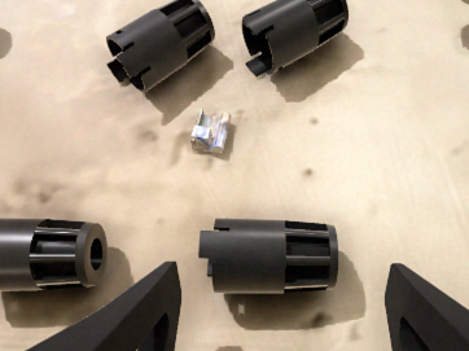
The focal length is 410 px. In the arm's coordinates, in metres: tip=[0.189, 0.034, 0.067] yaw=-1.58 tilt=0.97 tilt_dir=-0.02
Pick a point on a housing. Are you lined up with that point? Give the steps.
Housing: at (140, 49)
Where the gripper would land if lowered vertically: (281, 286)
Gap right in the image ≈ -0.053 m
Gap up in the image ≈ 0.090 m
Image right, in the arm's axes = (cos(yaw), sin(yaw)) = (cos(-1.58), sin(-1.58)) = (-0.009, -1.000)
Image up, in the arm's axes = (-sin(yaw), cos(yaw)) = (1.000, -0.009)
Move = gap right * image right + gap up * image up = -0.053 * (-0.009, -1.000) + 0.090 * (1.000, -0.009) = (0.090, 0.052) m
Target = tip + move = (0.189, 0.034) + (0.090, 0.052) = (0.279, 0.086) m
Length of the move = sqrt(0.090^2 + 0.052^2) = 0.104 m
Lined up (within 0.02 m)? 0.104 >= 0.02, so no
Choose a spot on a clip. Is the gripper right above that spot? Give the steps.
Clip: at (213, 140)
Where the gripper would land if lowered vertically: (281, 286)
Gap right in the image ≈ -0.027 m
Gap up in the image ≈ 0.062 m
Image right, in the arm's axes = (cos(yaw), sin(yaw)) = (cos(-1.58), sin(-1.58)) = (-0.009, -1.000)
Image up, in the arm's axes = (-sin(yaw), cos(yaw)) = (1.000, -0.009)
Move = gap right * image right + gap up * image up = -0.027 * (-0.009, -1.000) + 0.062 * (1.000, -0.009) = (0.062, 0.026) m
Target = tip + move = (0.189, 0.034) + (0.062, 0.026) = (0.251, 0.060) m
Length of the move = sqrt(0.062^2 + 0.026^2) = 0.067 m
Lined up (within 0.02 m)? 0.067 >= 0.02, so no
